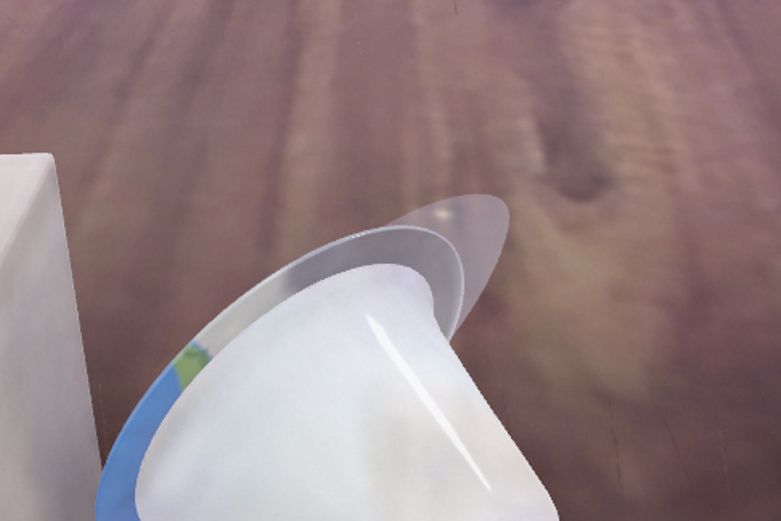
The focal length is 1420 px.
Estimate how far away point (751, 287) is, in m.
0.219
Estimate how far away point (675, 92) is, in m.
0.293
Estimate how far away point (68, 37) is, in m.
0.359
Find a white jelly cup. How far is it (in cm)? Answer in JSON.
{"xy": [343, 362], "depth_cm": 13.7}
